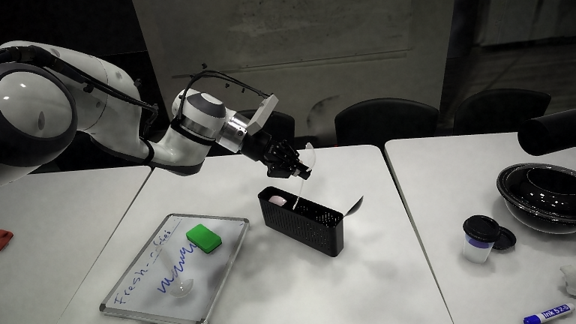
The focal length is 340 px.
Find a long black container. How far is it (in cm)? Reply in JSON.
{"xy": [307, 219], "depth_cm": 89.1}
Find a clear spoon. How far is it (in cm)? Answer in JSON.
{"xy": [311, 154], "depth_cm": 79.9}
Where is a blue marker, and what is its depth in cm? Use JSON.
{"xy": [543, 316], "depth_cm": 70.5}
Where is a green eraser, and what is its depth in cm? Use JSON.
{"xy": [199, 238], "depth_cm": 97.1}
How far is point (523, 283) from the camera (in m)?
0.794
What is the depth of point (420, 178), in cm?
116.2
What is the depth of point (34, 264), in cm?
100.7
